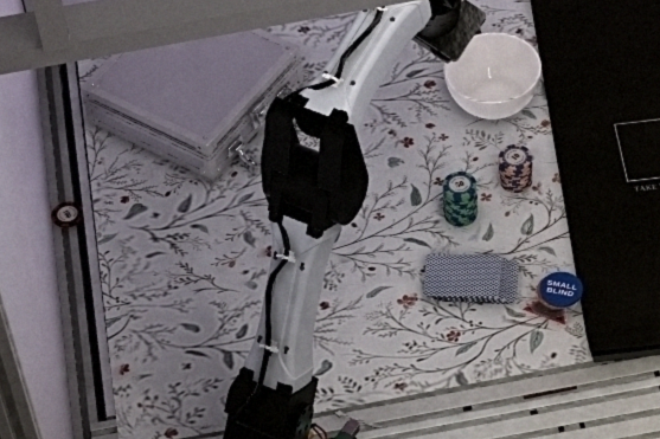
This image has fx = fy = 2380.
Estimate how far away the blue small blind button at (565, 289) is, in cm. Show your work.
Actual span ≈ 5.0 cm
Endpoints: (539, 289), (582, 289)
Span in the image = 582 − 539 = 43 px
Distance from the camera = focal length × actual span / span in the image = 2380 × 5.0 / 43 = 276.7 cm
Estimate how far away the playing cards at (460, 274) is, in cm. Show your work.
Actual span ≈ 8.8 cm
Endpoints: (425, 273), (499, 277)
Span in the image = √((499 − 425)² + (277 − 273)²) = 74 px
Distance from the camera = focal length × actual span / span in the image = 2380 × 8.8 / 74 = 283.0 cm
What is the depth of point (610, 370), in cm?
272.0
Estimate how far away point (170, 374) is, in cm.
274.0
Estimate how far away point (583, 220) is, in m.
2.86
